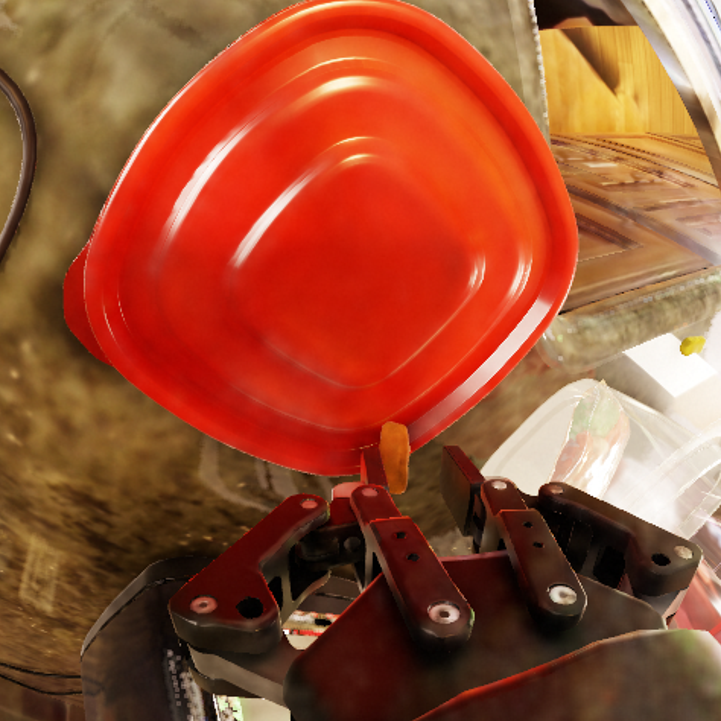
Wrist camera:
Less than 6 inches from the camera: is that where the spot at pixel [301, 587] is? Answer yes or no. yes
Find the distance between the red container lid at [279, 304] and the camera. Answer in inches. 4.9
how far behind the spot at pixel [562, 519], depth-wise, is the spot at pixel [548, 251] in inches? 1.4
